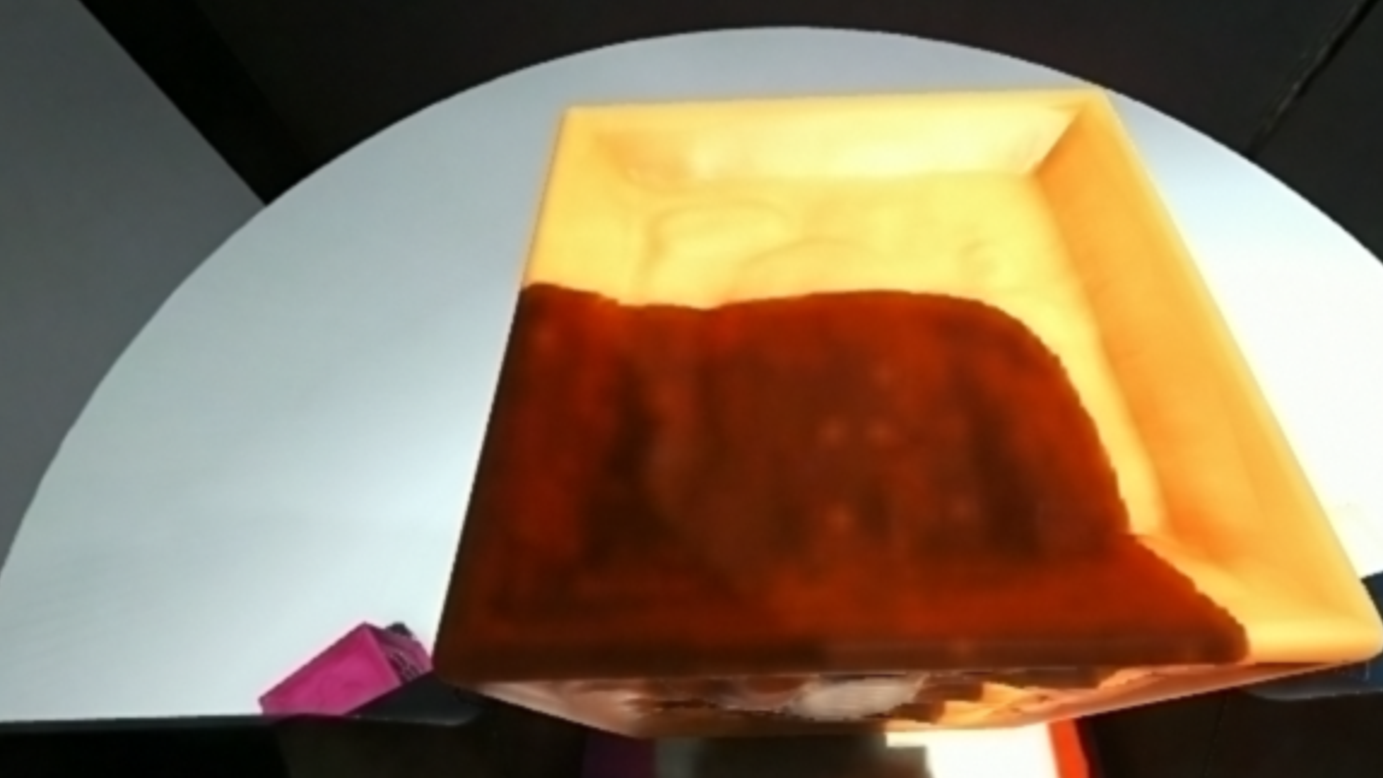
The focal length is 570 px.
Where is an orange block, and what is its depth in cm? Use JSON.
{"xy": [960, 405], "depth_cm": 4.2}
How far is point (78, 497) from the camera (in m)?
0.38
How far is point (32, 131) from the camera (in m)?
0.58
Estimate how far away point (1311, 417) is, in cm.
39.1
